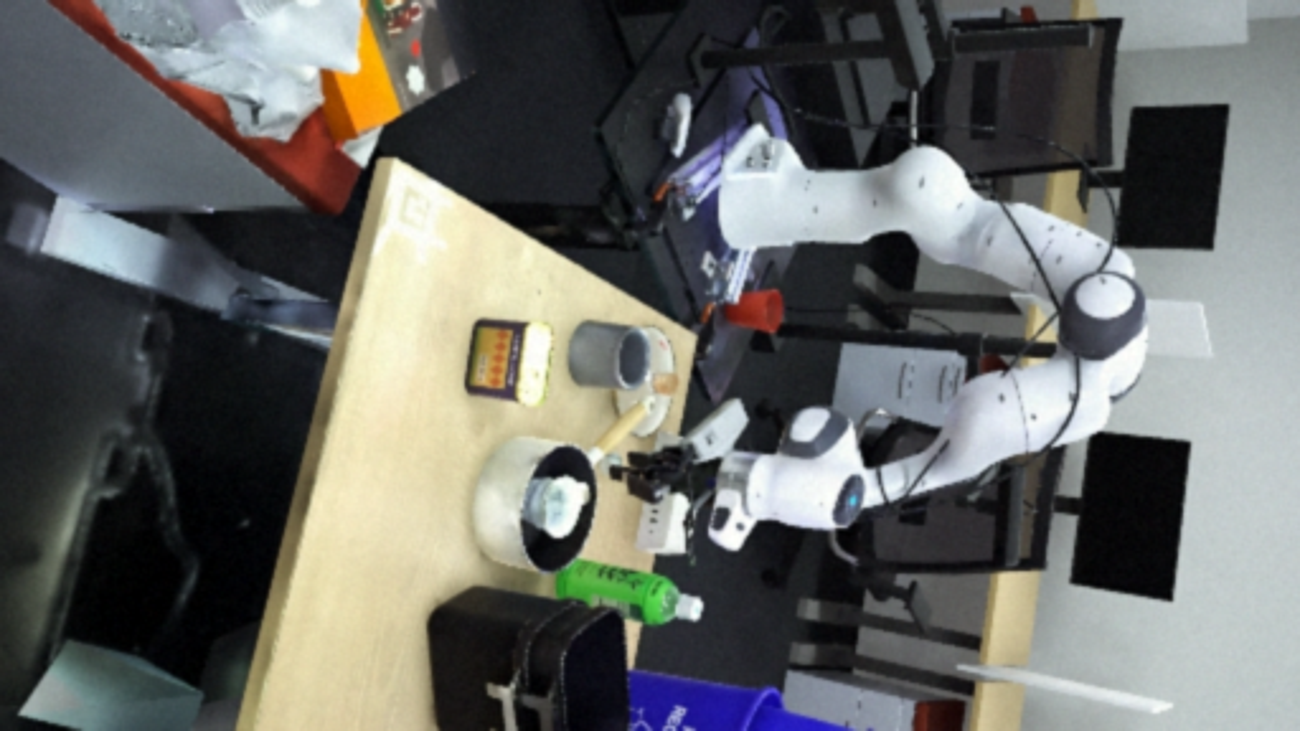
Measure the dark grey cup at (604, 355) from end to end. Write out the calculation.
Actual size ≈ 11.6 cm
Edge pixels: (569, 352), (649, 359)
Size in pixels = √((649 − 569)² + (359 − 352)²) = 80 px
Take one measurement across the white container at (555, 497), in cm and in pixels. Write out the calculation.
Actual size ≈ 7.1 cm
Edge pixels: (538, 527), (567, 477)
Size in pixels = √((567 − 538)² + (527 − 477)²) = 58 px
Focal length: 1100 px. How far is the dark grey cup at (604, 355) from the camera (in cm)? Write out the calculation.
Depth = focal length × actual size / size in pixels = 1100 × 11.6 / 80 = 159.5 cm
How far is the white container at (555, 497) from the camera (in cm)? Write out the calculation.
Depth = focal length × actual size / size in pixels = 1100 × 7.1 / 58 = 134.7 cm
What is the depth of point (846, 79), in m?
2.09
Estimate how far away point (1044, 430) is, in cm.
138.4
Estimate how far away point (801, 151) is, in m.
2.17
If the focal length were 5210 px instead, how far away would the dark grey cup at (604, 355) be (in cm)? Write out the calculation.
Depth = focal length × actual size / size in pixels = 5210 × 11.6 / 80 = 755.5 cm
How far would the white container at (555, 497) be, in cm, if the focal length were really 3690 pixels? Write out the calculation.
Depth = focal length × actual size / size in pixels = 3690 × 7.1 / 58 = 451.7 cm
